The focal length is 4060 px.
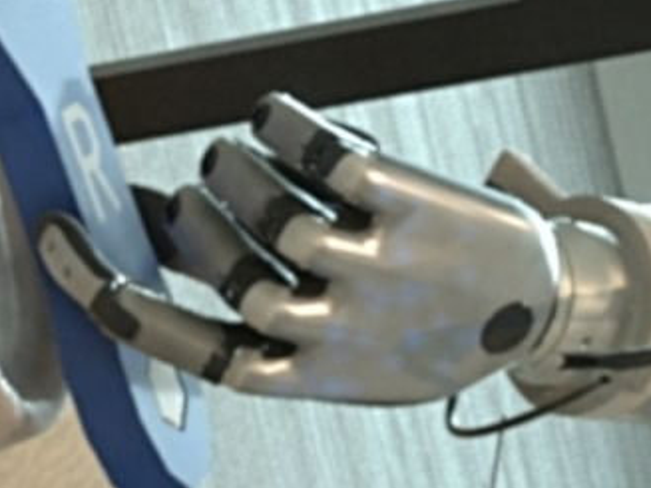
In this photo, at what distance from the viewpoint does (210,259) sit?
104.5cm

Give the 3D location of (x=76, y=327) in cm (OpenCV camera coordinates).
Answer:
(-6.5, 2.2, 106.4)

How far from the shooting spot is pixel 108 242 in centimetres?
107.3

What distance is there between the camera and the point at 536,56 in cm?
118.0

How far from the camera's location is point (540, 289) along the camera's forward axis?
1079 mm

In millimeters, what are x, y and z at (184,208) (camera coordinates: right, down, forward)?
(-37, -9, 1057)

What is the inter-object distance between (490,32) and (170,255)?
0.443 feet

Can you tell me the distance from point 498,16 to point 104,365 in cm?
18.9

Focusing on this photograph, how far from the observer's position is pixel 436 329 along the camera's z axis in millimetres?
1064

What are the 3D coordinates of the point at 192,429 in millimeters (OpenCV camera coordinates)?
(-36, 50, 1091)

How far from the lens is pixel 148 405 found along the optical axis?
106.7 centimetres

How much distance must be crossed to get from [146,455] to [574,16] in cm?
20.1

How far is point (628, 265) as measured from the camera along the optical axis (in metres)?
1.106

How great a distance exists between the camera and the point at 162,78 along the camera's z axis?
1.212 m

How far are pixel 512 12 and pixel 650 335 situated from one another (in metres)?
0.126

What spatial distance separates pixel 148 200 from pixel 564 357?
12.4 centimetres

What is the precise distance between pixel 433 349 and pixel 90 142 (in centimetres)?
10.7

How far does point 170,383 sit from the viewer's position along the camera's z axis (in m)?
1.086
